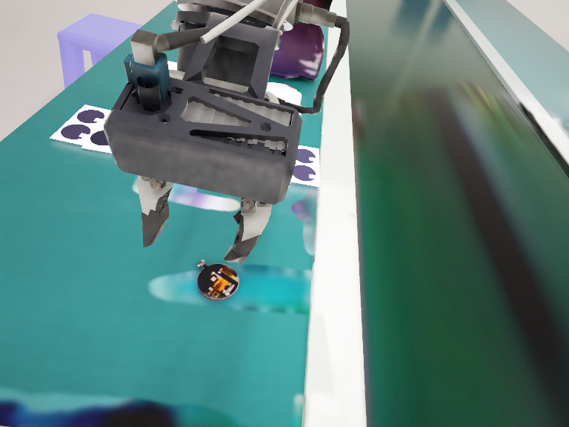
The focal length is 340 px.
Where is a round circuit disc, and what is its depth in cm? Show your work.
Pixel: (210, 282)
Endpoints: (197, 277), (238, 286)
Size in pixels = √((238 − 197)² + (286 − 277)²) = 42 px
Physical size ≈ 4.6 cm
Depth = focal length × physical size ÷ size in pixels = 340 × 4.6 ÷ 42 = 37.2 cm
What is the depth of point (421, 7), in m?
1.418
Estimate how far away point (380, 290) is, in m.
0.417
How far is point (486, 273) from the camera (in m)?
0.468
